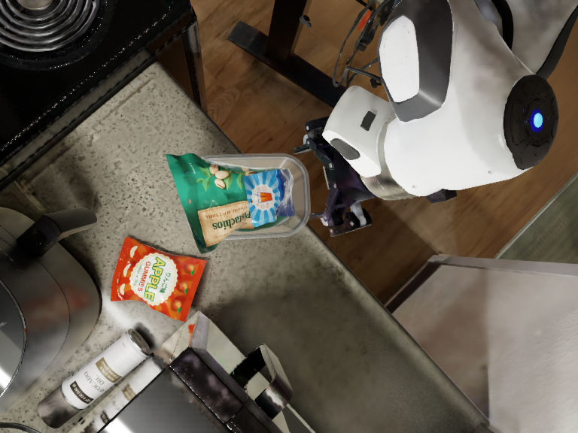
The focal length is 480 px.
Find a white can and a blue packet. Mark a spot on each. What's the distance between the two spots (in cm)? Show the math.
White can: at (115, 362), depth ≈ 72.7 cm
Blue packet: at (266, 194), depth ≈ 74.1 cm
Offset in the image plane ≈ 34.1 cm
Depth offset = 74.1 - 72.7 = 1.4 cm
Distance = √(offset in the image plane² + depth offset²) = √(34.1² + 1.4²) = 34.1 cm
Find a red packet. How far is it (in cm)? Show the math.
Position in the image: (147, 278)
Opposite edges: (115, 268), (195, 292)
Apparent span = √((195 - 115)² + (292 - 268)²) = 84 px
Real span ≈ 13.2 cm
Distance = focal length × real span / apparent span = 480 × 13.2 / 84 = 75.4 cm
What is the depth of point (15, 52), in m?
0.73
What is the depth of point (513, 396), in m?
0.88
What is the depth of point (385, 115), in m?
0.48
